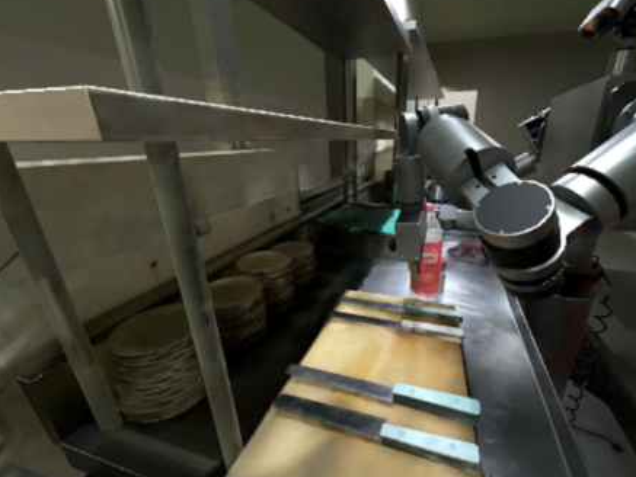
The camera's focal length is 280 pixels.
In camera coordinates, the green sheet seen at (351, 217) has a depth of 116.1 centimetres.
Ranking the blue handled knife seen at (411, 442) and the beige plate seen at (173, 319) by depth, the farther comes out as the beige plate.
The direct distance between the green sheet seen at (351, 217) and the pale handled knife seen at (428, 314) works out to 63.8 centimetres.
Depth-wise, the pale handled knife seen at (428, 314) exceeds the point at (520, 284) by 30.4 centimetres.
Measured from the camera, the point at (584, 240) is 59.0 centimetres away.
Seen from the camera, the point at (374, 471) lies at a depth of 32.8 centimetres.
